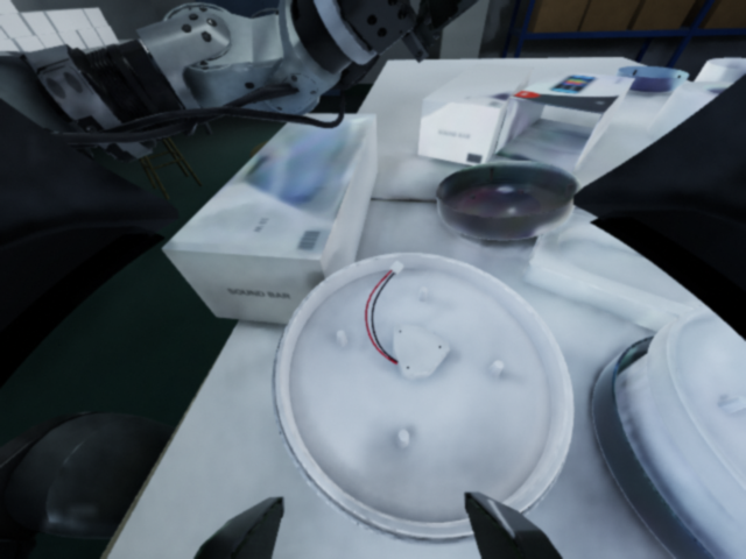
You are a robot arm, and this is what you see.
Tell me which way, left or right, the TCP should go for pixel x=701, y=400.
Right.
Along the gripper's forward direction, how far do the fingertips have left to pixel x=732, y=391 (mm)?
73 millimeters.
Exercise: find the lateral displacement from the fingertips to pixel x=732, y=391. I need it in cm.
21.2 centimeters to the right.
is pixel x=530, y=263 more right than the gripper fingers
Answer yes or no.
Yes.
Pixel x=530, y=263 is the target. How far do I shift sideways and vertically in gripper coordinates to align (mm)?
173 millimeters to the right, 96 millimeters up.
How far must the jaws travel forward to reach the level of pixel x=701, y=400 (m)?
0.071 meters.
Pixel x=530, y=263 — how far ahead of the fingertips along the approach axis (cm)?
20.7 centimeters.
